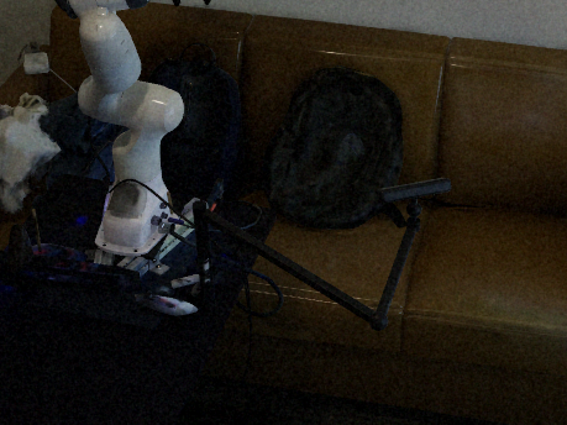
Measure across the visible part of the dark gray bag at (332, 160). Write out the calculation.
Real size ≈ 46.5 cm
Endpoints: (314, 228), (357, 70)
Apparent size = √((357 − 314)² + (228 − 70)²) = 164 px
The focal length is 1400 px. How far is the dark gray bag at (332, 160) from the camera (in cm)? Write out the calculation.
Depth = focal length × real size ÷ apparent size = 1400 × 46.5 ÷ 164 = 397.0 cm
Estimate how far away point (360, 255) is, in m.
3.843
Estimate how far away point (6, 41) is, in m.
4.396
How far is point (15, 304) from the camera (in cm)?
327.2
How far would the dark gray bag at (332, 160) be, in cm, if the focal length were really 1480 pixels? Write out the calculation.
Depth = focal length × real size ÷ apparent size = 1480 × 46.5 ÷ 164 = 419.6 cm
